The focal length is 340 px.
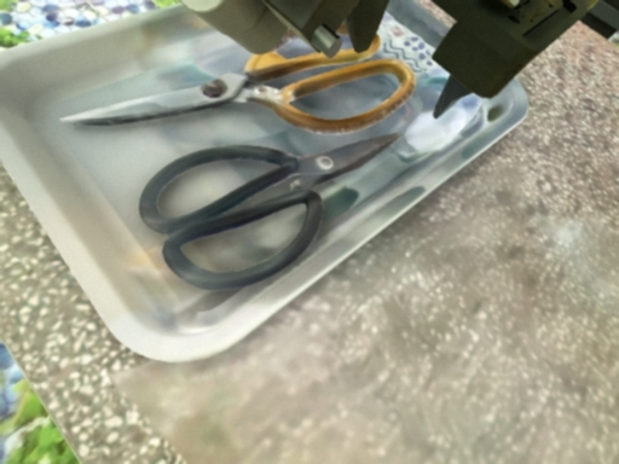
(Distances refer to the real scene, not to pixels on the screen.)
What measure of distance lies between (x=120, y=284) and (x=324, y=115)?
15.9 centimetres

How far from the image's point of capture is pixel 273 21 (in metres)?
0.074

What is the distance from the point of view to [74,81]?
0.653 feet

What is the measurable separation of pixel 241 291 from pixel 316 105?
0.137 m

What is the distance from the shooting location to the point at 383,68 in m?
0.230

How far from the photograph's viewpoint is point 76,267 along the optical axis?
13.5 centimetres

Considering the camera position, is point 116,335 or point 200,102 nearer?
point 116,335

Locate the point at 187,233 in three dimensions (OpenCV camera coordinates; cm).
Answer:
(-5.9, 0.1, 16.5)

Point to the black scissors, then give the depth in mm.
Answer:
[336, 162], 201 mm

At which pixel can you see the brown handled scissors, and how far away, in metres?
(113,112), 0.187 metres

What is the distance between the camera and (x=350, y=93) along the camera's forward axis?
0.787ft

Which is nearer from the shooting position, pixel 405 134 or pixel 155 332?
pixel 155 332

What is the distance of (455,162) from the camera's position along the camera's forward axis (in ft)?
0.650

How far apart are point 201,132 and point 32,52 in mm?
95

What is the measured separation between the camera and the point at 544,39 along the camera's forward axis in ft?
0.278

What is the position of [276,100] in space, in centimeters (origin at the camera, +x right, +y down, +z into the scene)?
(-2.0, -7.9, 20.3)

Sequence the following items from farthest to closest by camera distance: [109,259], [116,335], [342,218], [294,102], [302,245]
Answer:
[294,102], [342,218], [302,245], [109,259], [116,335]

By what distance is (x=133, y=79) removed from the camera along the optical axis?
0.211 m

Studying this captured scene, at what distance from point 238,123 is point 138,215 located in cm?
8.2
